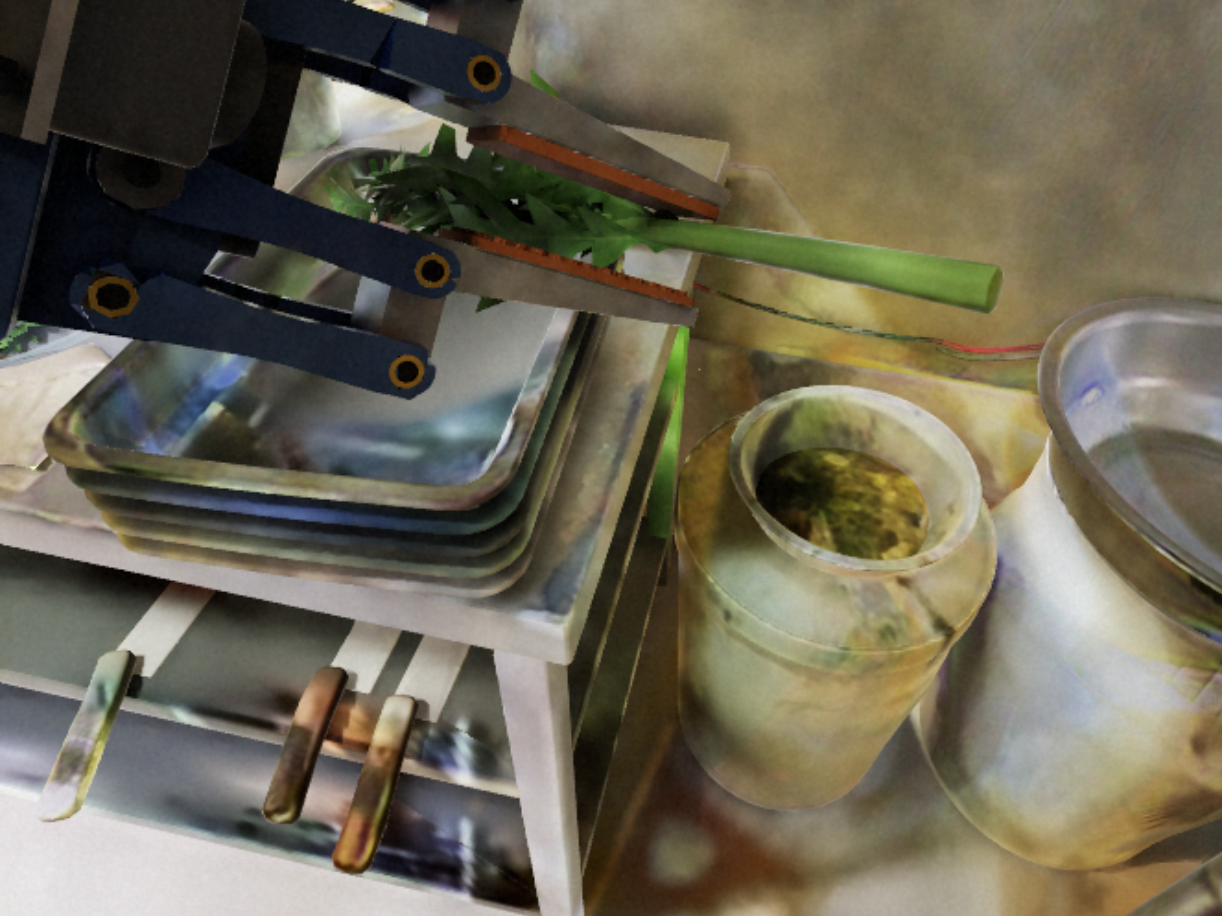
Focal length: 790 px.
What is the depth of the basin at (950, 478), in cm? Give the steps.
Physical size ~ 26.5 cm
Edge pixels: (733, 481), (980, 481)
Size in pixels = 980 - 733 = 247 px
Distance from the camera = focal length * physical size / size in pixels = 790 * 26.5 / 247 = 84.8 cm
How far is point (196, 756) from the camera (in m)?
0.97
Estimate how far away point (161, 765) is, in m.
0.96
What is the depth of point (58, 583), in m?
0.75
